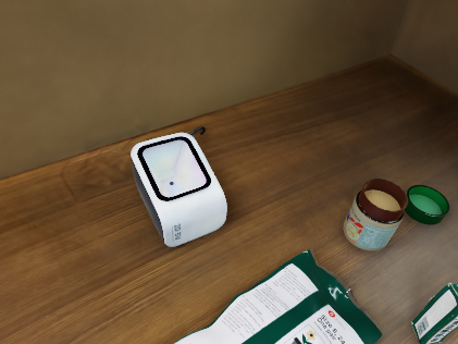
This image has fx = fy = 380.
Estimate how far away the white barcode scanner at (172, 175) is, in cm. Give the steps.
True size ≈ 14.0 cm
Endpoints: (154, 138), (203, 236)
Size in the image = sqrt((203 - 154)^2 + (236 - 138)^2) = 110 px
Distance = focal length * true size / size in the image = 380 * 14.0 / 110 = 48.4 cm
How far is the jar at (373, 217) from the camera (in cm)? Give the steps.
True size ≈ 10.0 cm
Endpoints: (358, 248), (391, 181)
Size in the image = sqrt((391 - 358)^2 + (248 - 181)^2) = 75 px
Distance = focal length * true size / size in the image = 380 * 10.0 / 75 = 50.7 cm
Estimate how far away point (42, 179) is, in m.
0.53
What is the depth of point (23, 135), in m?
0.51
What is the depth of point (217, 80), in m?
0.67
